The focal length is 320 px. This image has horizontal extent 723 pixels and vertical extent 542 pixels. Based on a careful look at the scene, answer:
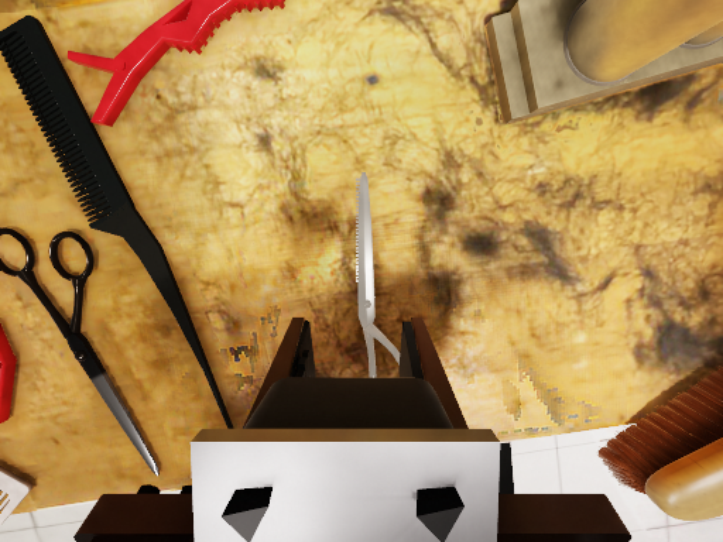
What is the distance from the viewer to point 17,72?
6.16 inches

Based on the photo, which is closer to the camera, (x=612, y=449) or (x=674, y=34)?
(x=674, y=34)

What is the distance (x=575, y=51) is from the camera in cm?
14.1

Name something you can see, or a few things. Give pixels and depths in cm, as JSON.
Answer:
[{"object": "black tail comb", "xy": [52, 92], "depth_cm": 15.7}, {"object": "black scissors", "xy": [85, 349], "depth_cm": 17.5}, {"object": "red hair clip", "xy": [205, 17], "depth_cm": 14.9}, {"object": "silver thinning shears", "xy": [366, 226], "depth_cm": 16.7}]

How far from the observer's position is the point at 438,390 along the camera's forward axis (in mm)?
84

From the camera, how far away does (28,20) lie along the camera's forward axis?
15.3 centimetres

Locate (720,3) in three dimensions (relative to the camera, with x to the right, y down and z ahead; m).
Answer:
(0.109, -0.081, 0.096)

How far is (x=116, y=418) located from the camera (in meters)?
0.181

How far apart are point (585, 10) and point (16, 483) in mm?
382

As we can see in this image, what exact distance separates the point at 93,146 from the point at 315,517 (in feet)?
0.677

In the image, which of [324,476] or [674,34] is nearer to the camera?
[324,476]

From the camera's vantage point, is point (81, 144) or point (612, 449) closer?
point (81, 144)

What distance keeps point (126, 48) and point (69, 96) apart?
3.9cm

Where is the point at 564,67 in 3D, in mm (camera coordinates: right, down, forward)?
(94, -95, 146)

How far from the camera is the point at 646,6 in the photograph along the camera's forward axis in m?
0.108

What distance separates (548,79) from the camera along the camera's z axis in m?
0.147

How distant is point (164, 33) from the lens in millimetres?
150

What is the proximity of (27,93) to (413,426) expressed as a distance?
0.781 feet
